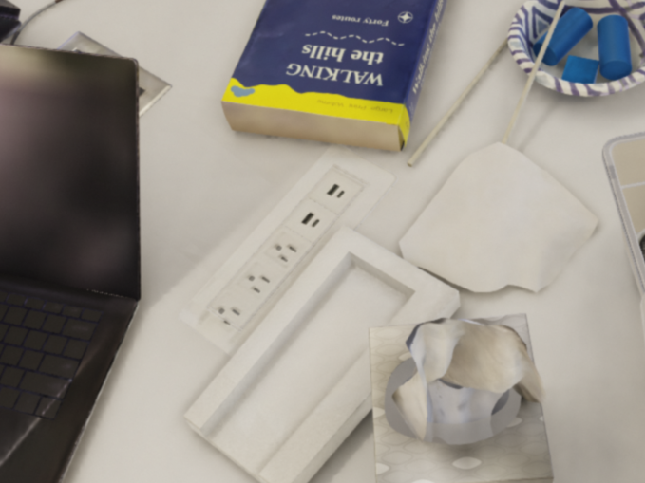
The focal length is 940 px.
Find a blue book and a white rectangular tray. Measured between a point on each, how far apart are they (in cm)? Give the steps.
Blue book: pixel (366, 67), depth ≈ 91.4 cm
White rectangular tray: pixel (273, 392), depth ≈ 76.5 cm
Gap in the image plane ≈ 29.0 cm
Depth gap = 91.4 - 76.5 = 14.9 cm
Straight-line distance = √(gap in the image plane² + depth gap²) = √(29.0² + 14.9²) = 32.6 cm
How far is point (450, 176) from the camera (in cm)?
85.2
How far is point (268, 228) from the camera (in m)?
0.874
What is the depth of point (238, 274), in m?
0.849
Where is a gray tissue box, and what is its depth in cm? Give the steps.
Location: (463, 462)
Edge pixels: (373, 435), (545, 424)
Size in the image = √((545 - 373)² + (435 - 424)²) = 172 px
Physical size ≈ 11.0 cm
Distance from the camera = focal length · physical size / size in the image = 940 · 11.0 / 172 = 60.1 cm
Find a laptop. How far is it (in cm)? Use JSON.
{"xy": [10, 342], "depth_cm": 83.0}
